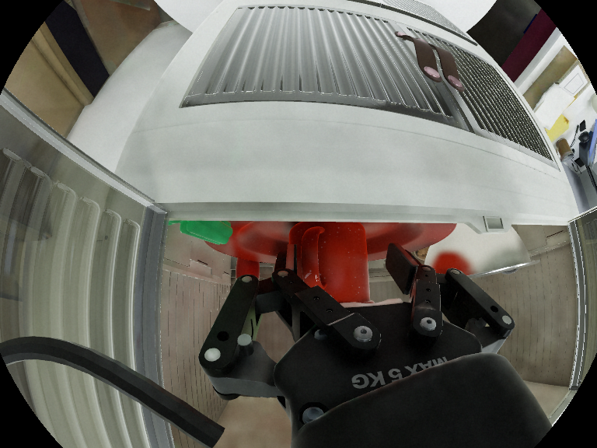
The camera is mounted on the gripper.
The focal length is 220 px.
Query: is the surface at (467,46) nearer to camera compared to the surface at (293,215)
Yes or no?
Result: no
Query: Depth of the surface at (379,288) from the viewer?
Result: 36.8 centimeters
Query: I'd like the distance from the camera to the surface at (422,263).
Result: 37.4 centimeters
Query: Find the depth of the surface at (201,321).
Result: 21.4 centimeters
